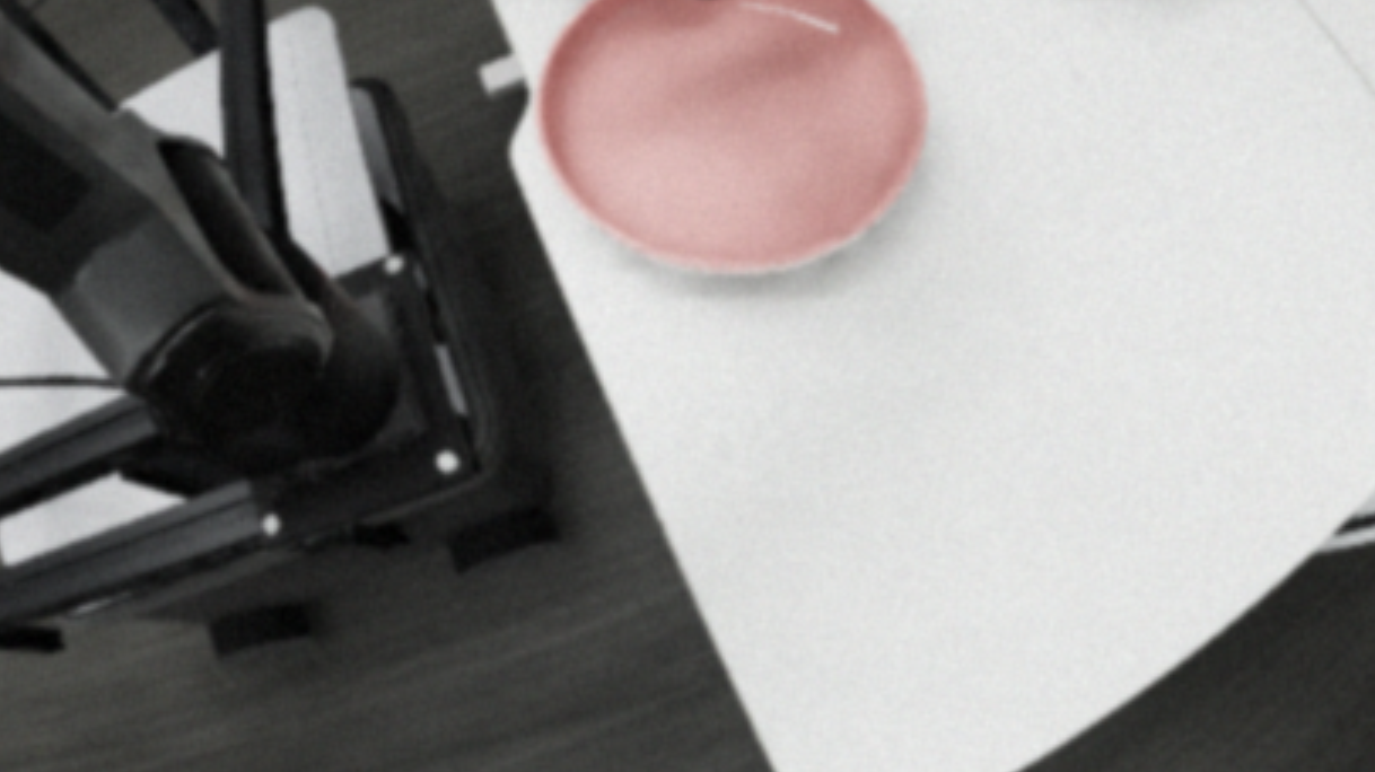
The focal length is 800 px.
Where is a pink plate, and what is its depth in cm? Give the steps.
Position in the image: (736, 106)
Edge pixels: (535, 115), (927, 123)
Span in the image = sqrt((927 - 535)**2 + (123 - 115)**2) = 392 px
Actual span ~ 20.7 cm
Distance = focal length * actual span / span in the image = 800 * 20.7 / 392 = 42.2 cm
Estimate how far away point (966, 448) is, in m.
0.361
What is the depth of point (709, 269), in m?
0.370
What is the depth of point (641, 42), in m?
0.456
